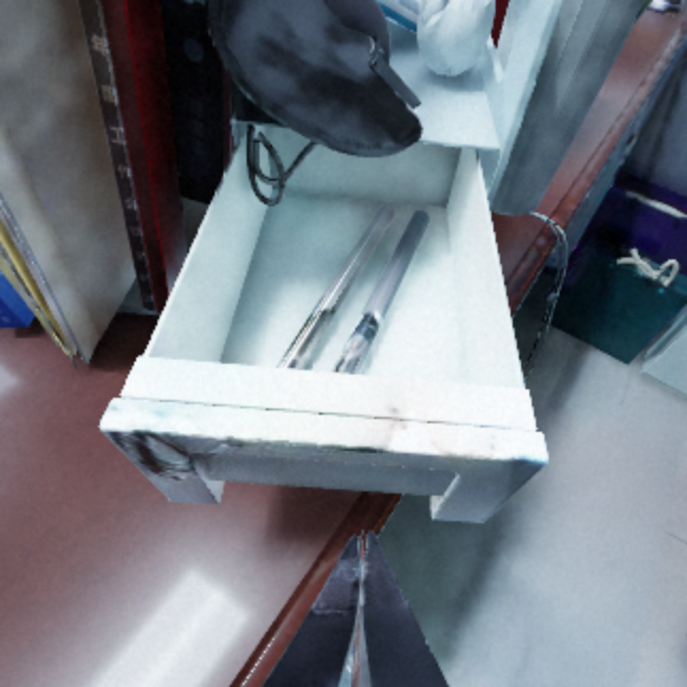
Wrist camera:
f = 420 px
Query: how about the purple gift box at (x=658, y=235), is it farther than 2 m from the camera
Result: nope
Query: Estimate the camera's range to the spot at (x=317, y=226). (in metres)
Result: 0.246 m from the camera.
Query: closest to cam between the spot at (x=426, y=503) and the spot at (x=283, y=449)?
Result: Pretty sure it's the spot at (x=283, y=449).
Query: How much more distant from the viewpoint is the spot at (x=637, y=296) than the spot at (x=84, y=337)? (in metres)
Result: Roughly 0.860 m farther from the camera.
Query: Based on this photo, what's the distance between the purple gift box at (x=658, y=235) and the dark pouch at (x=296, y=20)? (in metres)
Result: Around 1.285 m, point to point.
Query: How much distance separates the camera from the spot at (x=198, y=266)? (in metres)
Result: Estimated at 0.157 m.
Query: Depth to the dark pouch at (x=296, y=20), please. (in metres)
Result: 0.177 m.
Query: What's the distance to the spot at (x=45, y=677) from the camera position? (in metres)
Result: Approximately 0.170 m.
